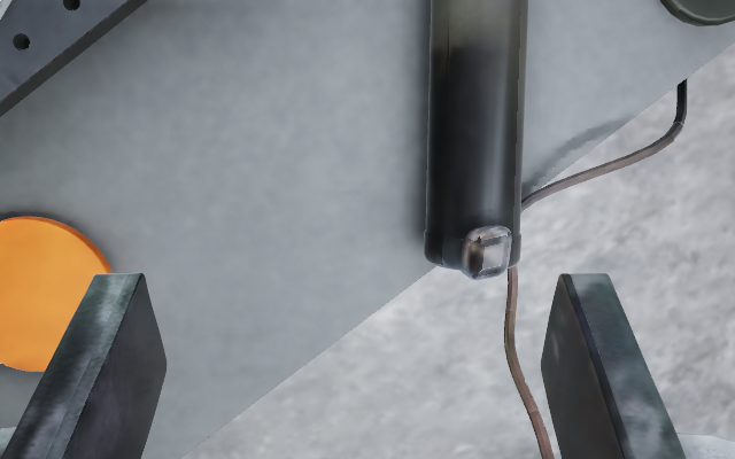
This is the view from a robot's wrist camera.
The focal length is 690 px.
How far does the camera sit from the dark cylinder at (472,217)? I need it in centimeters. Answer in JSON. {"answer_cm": 27.1}
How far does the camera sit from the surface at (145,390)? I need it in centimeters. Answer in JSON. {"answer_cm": 9.9}
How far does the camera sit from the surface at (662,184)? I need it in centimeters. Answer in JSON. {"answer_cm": 126.4}
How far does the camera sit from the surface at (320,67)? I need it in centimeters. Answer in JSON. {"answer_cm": 29.6}
